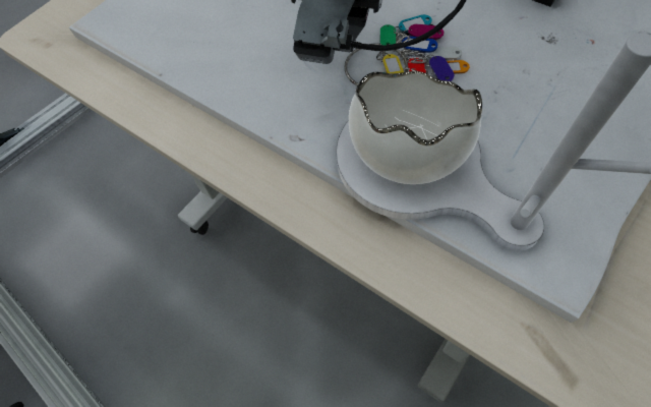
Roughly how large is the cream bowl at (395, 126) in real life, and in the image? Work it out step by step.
Actual span ≈ 12.4 cm
Opposite edges: (349, 127), (479, 127)
Apparent span = 479 − 349 = 130 px
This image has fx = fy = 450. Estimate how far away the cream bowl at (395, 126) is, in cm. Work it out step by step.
Distance = focal length × actual span / apparent span = 450 × 12.4 / 130 = 42.9 cm
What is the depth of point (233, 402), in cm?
100.4
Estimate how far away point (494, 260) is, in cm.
46.0
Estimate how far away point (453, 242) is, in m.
0.47
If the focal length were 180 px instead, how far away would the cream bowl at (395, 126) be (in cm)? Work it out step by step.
Distance = focal length × actual span / apparent span = 180 × 12.4 / 130 = 17.2 cm
